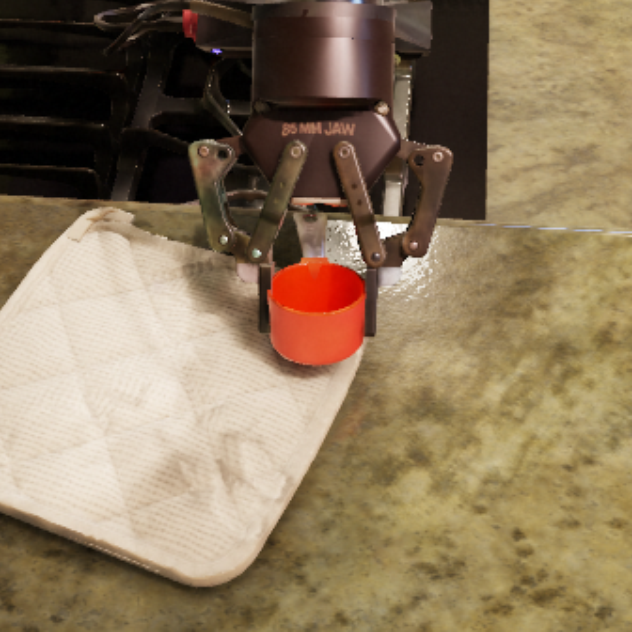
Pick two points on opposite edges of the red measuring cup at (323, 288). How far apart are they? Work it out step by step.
Real size ≈ 5.0 cm
Edge pixels: (272, 288), (364, 288)
Size in the image = 364 − 272 = 92 px
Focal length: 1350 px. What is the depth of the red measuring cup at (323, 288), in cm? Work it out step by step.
Distance from the camera = focal length × real size ÷ size in the image = 1350 × 5.0 ÷ 92 = 73.4 cm
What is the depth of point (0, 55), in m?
1.212
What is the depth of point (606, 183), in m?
1.096
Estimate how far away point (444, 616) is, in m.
0.650
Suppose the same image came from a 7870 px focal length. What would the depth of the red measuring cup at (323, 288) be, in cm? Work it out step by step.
Distance from the camera = focal length × real size ÷ size in the image = 7870 × 5.0 ÷ 92 = 427.7 cm
